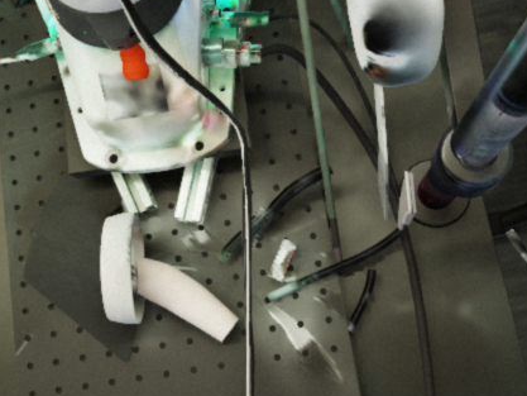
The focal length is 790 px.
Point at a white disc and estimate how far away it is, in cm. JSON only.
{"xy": [120, 230], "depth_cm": 66.5}
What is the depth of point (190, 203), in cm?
73.5
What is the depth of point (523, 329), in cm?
136.7
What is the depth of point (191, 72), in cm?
66.4
